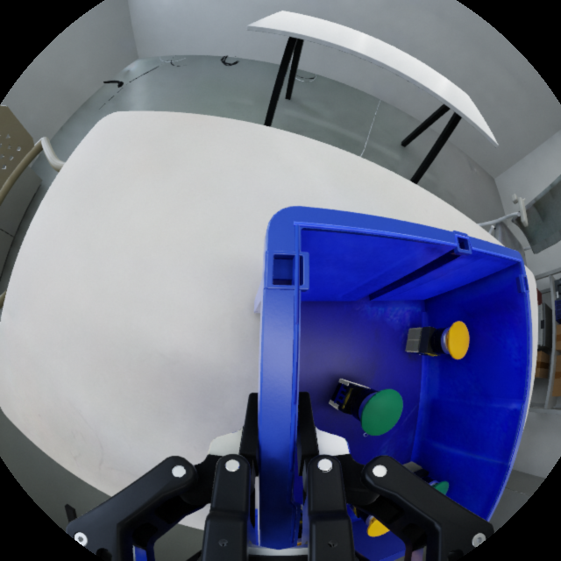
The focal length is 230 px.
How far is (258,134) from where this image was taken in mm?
307

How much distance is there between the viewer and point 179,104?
3.940 feet

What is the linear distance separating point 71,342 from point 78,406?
3.31 inches

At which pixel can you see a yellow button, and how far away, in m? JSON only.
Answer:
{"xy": [458, 336], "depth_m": 0.175}

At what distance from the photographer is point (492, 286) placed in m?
0.164

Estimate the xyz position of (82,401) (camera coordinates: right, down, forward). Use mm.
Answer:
(-247, 151, 180)

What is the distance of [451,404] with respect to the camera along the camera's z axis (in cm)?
18.6

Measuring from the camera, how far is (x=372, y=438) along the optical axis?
0.696 ft

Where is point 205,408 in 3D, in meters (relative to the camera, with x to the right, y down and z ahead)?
(-0.081, 0.139, 0.211)

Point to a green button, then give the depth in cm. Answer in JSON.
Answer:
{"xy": [351, 395], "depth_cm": 18.5}

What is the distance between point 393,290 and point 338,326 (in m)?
0.070

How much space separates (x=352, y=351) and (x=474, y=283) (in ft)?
0.526

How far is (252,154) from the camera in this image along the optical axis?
0.966 feet

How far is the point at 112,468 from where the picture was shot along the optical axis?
16.3 cm

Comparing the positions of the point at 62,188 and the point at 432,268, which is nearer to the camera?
the point at 432,268

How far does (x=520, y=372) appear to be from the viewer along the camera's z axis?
4.50 inches

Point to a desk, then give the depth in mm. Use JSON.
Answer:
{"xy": [407, 67], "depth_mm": 612}

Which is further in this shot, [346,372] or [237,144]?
[237,144]

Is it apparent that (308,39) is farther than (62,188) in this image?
Yes

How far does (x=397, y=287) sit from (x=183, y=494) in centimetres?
22.1
